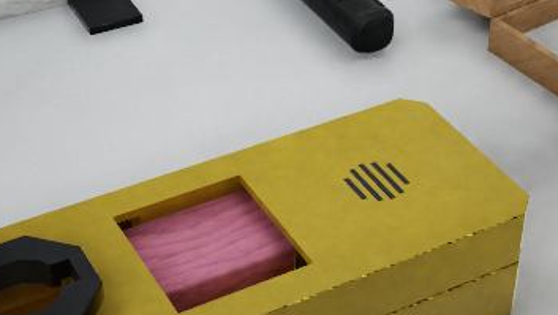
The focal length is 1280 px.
Input: Quick sanity check: pixel (497, 271) more than 710 mm out from the camera? Reply YES or NO.
Output: NO
Input: From the camera's point of view, is the black hammer at (340, 8) more than 200 mm away? Reply YES or NO.
Output: YES
Input: Tell me which of pixel (506, 279) and pixel (297, 122) is more distant from the lens.
Output: Pixel (297, 122)
Input: distance the black hammer at (340, 8) and pixel (169, 174)
Output: 162 mm
Input: Tell me the distance from the camera to pixel (343, 124).
Output: 434 mm
Input: Camera distance of pixel (169, 174)?
Output: 412 mm
Input: Camera distance of pixel (67, 265)?
Output: 371 mm
